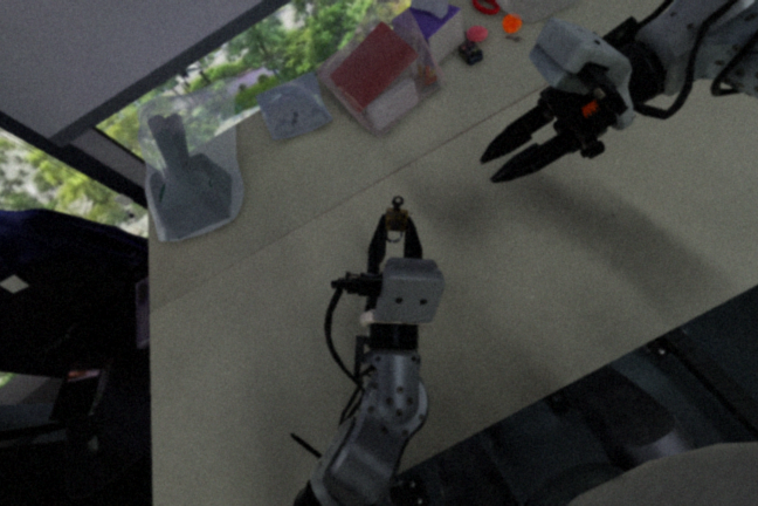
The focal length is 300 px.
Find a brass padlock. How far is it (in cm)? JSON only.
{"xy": [394, 214], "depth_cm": 32.2}
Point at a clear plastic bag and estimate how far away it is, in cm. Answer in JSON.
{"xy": [388, 53], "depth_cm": 53.6}
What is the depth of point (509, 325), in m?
0.376
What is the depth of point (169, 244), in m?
0.616
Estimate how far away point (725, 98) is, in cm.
42.5
